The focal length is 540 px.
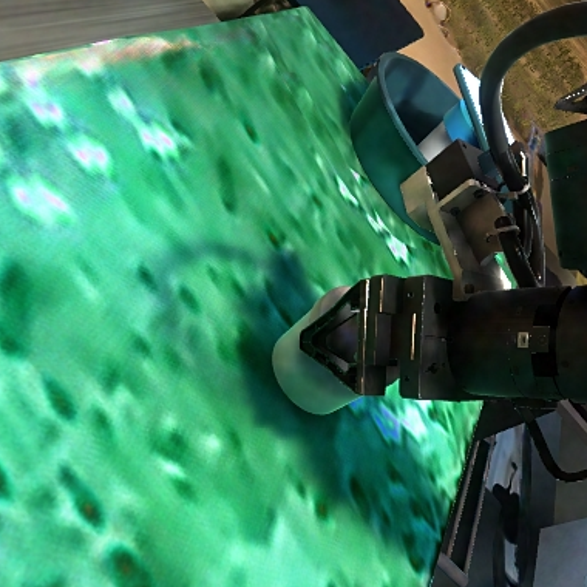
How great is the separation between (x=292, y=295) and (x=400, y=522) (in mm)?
196

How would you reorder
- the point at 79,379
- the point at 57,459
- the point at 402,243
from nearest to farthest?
1. the point at 57,459
2. the point at 79,379
3. the point at 402,243

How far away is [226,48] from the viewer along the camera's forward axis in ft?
1.929

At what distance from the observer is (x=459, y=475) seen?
1.518 ft

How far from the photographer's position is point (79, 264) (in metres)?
0.335

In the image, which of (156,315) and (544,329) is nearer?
(544,329)

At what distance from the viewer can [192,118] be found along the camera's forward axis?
48.8 centimetres

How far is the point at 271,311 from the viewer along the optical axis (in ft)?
1.382

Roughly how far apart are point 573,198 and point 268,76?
0.460 m

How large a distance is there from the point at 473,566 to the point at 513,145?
129.3 cm

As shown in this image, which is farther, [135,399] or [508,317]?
[135,399]

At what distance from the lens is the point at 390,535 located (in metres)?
0.375

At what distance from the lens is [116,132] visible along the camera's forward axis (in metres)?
0.418

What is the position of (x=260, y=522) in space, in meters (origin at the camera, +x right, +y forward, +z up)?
(-0.020, 0.316, -0.140)

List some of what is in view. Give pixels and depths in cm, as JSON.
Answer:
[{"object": "metal grate", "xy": [454, 570], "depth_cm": 120.4}]

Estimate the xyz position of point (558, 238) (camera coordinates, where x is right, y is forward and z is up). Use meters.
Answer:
(0.115, 0.238, 0.023)

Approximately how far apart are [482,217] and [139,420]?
0.225m

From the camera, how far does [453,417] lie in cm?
50.2
